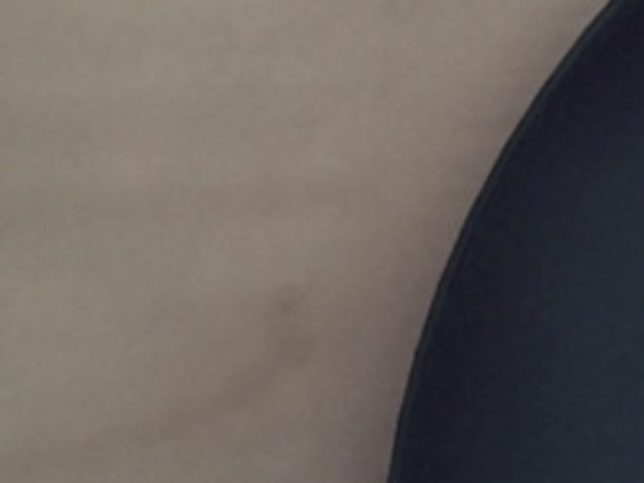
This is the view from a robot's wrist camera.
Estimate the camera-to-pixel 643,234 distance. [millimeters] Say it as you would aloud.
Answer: one hundred forty-one millimetres
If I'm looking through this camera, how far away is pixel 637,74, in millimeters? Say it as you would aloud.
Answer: one hundred forty millimetres
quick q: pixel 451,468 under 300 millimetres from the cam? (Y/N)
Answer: Y
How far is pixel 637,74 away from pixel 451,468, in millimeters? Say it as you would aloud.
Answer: forty-five millimetres
